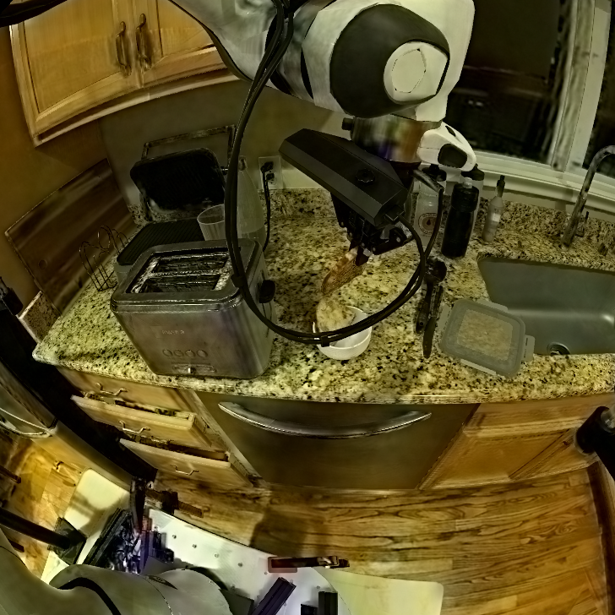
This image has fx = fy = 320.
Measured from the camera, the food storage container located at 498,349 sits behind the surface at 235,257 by 12.8 inches.
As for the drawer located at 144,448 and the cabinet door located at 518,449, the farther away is the drawer.
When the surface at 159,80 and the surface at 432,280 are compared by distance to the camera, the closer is the surface at 159,80.
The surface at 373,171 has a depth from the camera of 9.5 inches.
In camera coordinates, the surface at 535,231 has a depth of 34.2 inches.
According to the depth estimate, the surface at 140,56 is 16.6 inches from the camera.
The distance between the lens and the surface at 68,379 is 30.5 inches.
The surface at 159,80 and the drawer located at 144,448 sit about 44.3 inches from each other.
